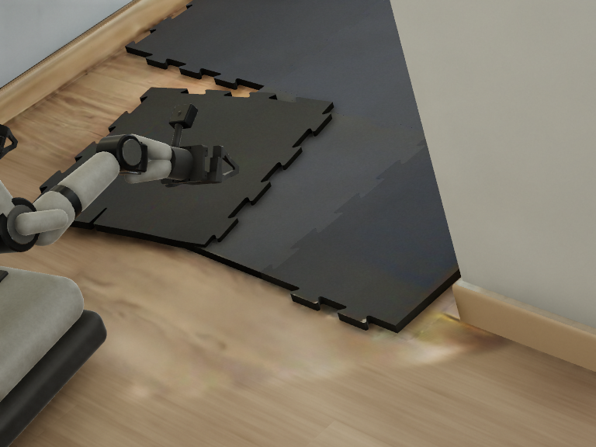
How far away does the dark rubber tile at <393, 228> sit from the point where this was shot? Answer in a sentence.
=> The dark rubber tile at <393, 228> lies at roughly 310 centimeters from the camera.
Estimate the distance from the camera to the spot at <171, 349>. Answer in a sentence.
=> From where the picture was taken, the spot at <171, 349> is about 300 centimeters away.
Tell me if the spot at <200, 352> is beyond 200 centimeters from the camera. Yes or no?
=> yes
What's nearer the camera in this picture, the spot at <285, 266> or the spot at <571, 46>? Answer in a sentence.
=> Measured from the camera, the closer of the spot at <285, 266> and the spot at <571, 46> is the spot at <571, 46>.
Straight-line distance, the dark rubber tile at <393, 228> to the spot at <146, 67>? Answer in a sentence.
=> From the dark rubber tile at <393, 228> to the spot at <146, 67> it is 103 centimeters.
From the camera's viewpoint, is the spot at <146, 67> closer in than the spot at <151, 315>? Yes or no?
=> no
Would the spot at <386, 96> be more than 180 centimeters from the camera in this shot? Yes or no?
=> yes
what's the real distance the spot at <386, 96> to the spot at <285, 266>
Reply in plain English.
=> Straight-line distance, the spot at <386, 96> to the spot at <285, 266>: 56 centimeters.
